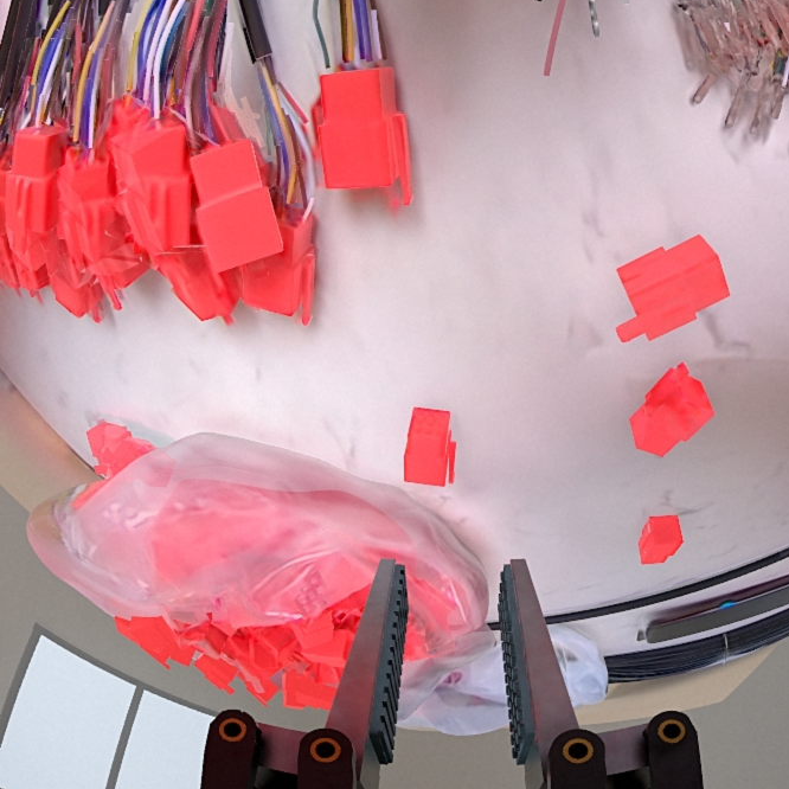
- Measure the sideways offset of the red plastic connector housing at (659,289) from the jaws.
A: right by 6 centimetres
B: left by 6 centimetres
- A
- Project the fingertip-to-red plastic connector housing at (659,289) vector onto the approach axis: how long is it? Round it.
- 1 centimetre
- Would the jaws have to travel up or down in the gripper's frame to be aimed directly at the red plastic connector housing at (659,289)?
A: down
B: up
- B
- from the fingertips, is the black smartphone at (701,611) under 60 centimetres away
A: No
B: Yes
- B
